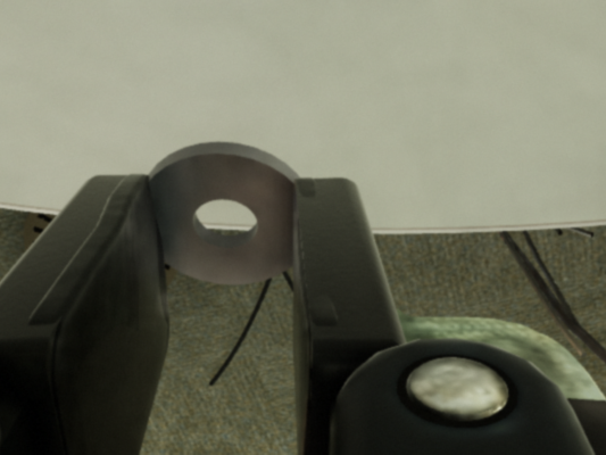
[INFO] more distant of the spot at pixel (202,125) / the washer at (187,183): the spot at pixel (202,125)
[INFO] the spot at pixel (524,294) distance from lens: 113.8cm
[INFO] distant one of the spot at pixel (238,192), the spot at pixel (455,3): the spot at pixel (455,3)
[INFO] the spot at pixel (141,51) camera distance: 19.0cm
[INFO] the spot at pixel (584,89) z distance from camera: 19.8cm
[INFO] the spot at pixel (524,294) distance from the washer at (187,183): 111.9cm
